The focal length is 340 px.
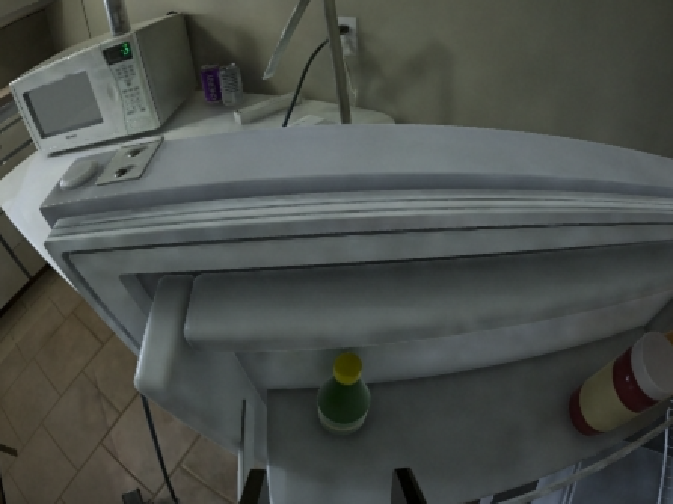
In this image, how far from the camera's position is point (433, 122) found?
821 mm

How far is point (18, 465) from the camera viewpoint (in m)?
0.692

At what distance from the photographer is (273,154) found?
14.8cm

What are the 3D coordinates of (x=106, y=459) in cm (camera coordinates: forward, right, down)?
(81.5, -79.4, 72.9)

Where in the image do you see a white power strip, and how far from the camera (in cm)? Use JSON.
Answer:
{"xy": [263, 110], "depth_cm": 83.3}

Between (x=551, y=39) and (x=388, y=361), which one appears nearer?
(x=388, y=361)

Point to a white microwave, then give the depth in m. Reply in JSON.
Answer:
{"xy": [83, 112], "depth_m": 0.717}

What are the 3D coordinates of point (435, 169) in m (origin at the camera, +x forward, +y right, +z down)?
(0.141, 0.044, -0.036)

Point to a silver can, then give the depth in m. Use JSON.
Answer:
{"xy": [118, 14], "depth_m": 0.593}

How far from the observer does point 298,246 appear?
14.4cm

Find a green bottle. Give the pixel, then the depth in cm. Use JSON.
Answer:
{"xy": [350, 391], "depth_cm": 22.0}

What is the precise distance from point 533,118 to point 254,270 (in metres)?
0.804

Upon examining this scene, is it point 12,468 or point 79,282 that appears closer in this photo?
point 79,282

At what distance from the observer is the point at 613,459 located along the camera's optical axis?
0.626ft

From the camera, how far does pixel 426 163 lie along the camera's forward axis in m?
0.144

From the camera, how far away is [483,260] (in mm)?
179

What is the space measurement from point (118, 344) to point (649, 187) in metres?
1.533

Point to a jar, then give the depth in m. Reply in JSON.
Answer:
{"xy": [617, 399], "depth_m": 0.211}

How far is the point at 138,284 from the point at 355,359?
0.467 ft

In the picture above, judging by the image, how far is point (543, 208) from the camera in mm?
139

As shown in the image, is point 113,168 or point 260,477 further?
point 113,168

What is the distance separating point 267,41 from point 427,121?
52.4 cm
